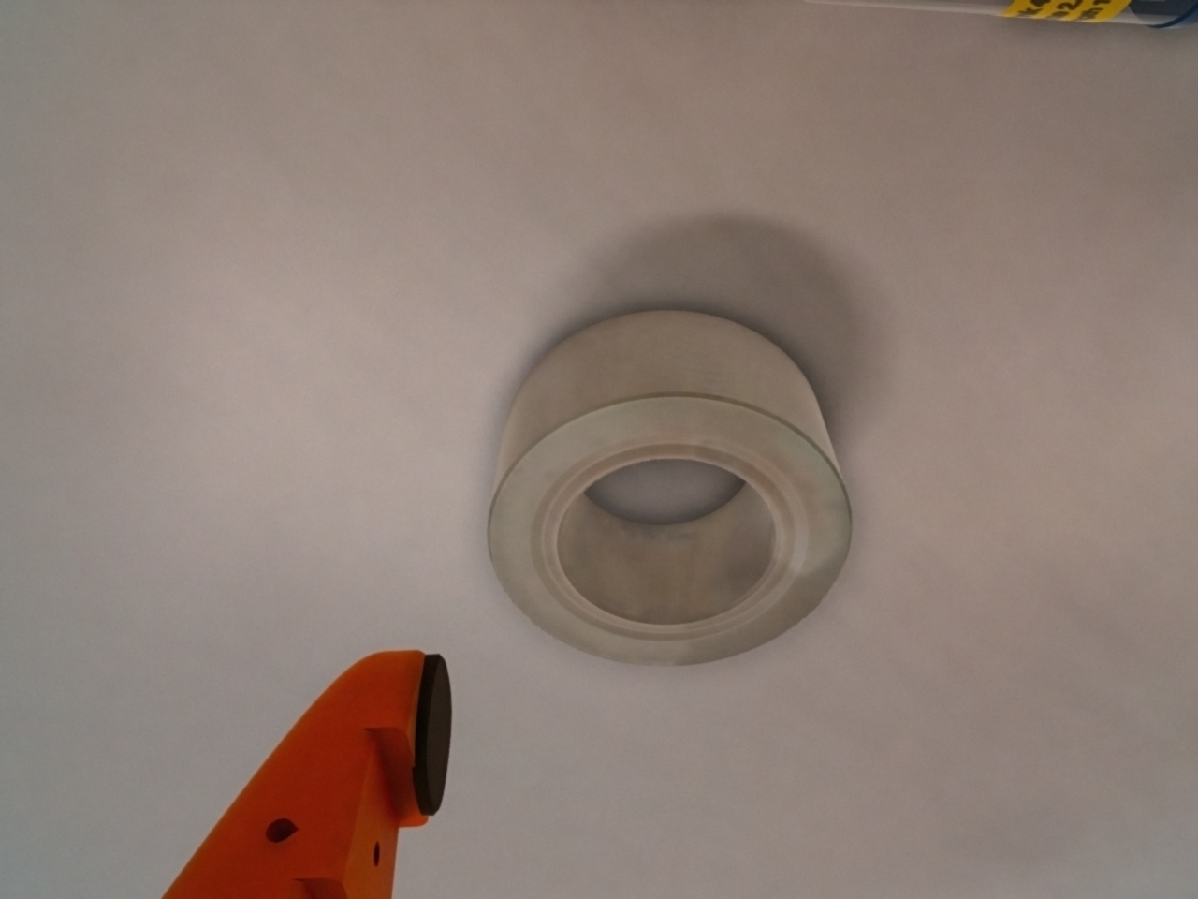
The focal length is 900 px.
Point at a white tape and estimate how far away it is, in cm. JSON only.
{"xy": [577, 403], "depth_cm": 9.8}
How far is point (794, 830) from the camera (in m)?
0.176
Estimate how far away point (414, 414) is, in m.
0.120
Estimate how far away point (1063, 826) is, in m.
0.174
